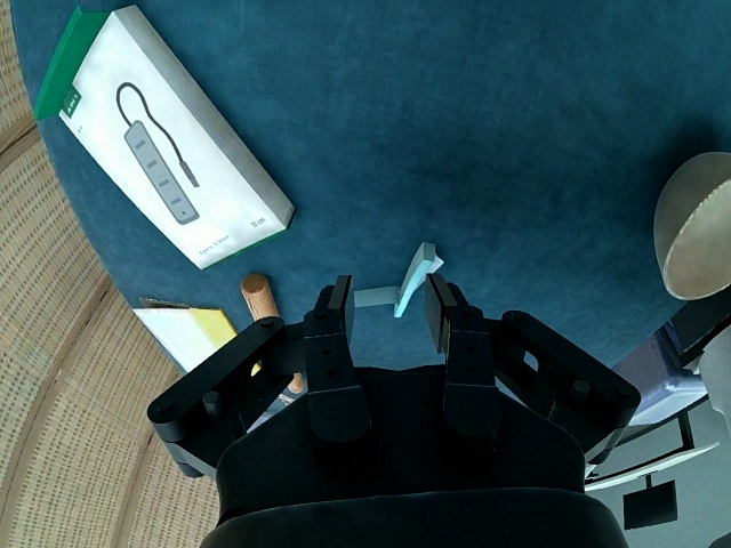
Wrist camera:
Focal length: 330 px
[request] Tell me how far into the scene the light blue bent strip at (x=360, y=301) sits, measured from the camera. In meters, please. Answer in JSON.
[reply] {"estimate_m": 0.280}
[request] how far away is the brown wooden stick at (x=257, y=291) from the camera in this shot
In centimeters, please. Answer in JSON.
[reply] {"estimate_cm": 27.8}
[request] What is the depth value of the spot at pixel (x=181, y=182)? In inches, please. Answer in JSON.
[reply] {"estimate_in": 7.6}
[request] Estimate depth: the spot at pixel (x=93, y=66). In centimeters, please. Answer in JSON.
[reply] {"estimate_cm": 12.7}
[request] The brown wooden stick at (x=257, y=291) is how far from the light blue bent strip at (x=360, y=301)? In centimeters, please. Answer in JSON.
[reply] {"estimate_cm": 9.2}
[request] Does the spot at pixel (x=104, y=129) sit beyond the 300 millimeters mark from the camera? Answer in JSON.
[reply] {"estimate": false}
